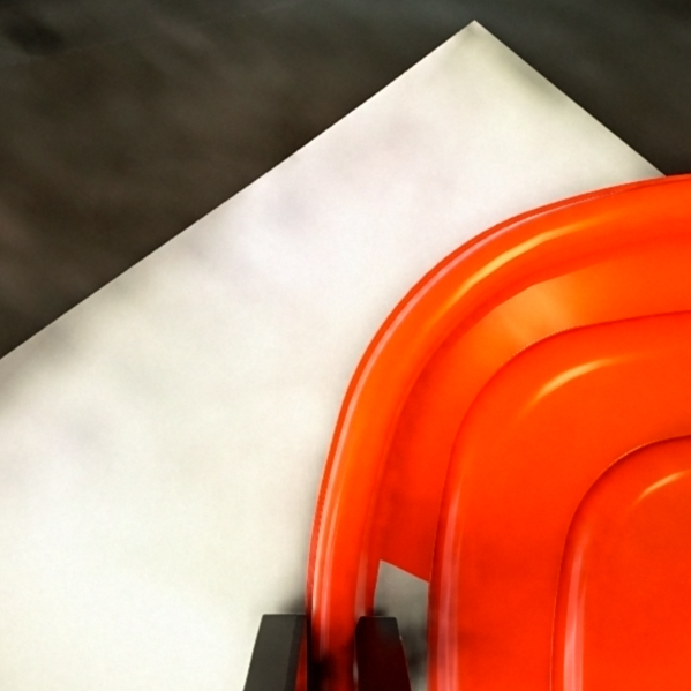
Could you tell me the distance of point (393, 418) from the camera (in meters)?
0.091

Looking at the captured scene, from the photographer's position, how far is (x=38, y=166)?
0.335ft

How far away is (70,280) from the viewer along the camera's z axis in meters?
0.103

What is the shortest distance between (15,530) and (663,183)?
0.114 m

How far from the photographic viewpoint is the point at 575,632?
0.095 meters

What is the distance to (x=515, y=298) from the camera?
10.0 centimetres

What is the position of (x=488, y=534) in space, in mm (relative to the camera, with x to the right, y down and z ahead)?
(22, 29, 98)

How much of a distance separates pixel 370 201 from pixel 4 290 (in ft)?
0.207

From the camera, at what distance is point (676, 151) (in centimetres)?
10.2

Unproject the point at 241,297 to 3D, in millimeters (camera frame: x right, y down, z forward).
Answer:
(-17, -8, 100)

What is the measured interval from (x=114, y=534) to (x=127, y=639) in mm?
17

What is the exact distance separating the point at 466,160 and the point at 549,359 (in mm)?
35

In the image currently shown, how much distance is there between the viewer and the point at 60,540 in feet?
0.336

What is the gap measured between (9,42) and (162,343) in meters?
0.057

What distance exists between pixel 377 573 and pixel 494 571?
0.061 feet

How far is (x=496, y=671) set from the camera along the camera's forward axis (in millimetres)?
99

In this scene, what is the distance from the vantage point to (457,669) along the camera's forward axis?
0.099m

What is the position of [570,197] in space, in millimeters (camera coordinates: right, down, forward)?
(35, -23, 96)
